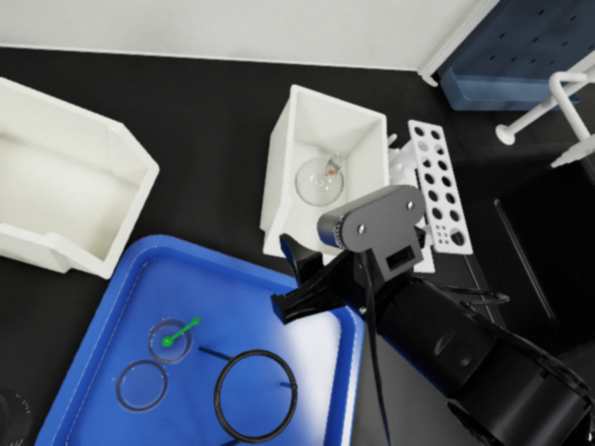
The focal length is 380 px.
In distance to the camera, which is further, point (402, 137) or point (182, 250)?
point (402, 137)

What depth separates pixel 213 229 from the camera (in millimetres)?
538

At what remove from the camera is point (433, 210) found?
27.95 inches

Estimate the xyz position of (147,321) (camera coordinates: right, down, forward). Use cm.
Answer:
(-18.3, 12.1, 45.9)

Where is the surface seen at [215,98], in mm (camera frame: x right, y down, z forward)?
(-137, -207, 628)

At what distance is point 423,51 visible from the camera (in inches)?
31.83

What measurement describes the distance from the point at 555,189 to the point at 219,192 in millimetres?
947

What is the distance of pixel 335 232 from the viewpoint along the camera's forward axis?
0.252 metres

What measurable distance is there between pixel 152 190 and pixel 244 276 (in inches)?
7.07

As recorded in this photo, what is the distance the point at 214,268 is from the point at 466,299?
438 mm

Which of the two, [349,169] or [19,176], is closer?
[19,176]

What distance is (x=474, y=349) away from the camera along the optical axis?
23.3 centimetres

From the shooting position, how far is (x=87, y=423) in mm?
401

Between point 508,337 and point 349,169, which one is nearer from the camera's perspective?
point 508,337

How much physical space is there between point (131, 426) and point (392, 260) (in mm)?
342

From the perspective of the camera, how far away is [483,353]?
0.751 feet

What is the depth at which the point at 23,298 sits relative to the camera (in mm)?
426
